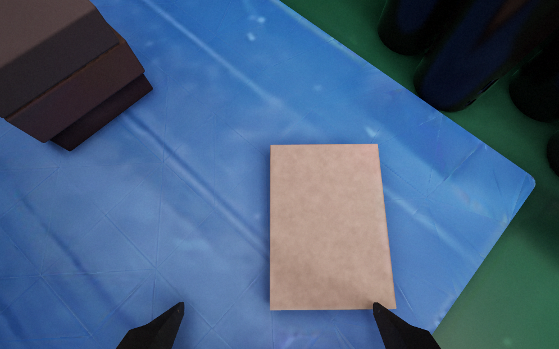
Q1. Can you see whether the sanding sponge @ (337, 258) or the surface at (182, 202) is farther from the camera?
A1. I think the surface at (182, 202).

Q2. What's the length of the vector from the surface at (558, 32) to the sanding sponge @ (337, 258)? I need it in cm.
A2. My estimate is 23.8 centimetres.

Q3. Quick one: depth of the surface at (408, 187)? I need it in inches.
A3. It's 8.1 inches away.

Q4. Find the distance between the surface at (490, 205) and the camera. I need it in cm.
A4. About 20.2 centimetres.

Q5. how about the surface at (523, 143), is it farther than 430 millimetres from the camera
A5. no

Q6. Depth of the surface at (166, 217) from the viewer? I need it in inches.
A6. It's 7.9 inches away.

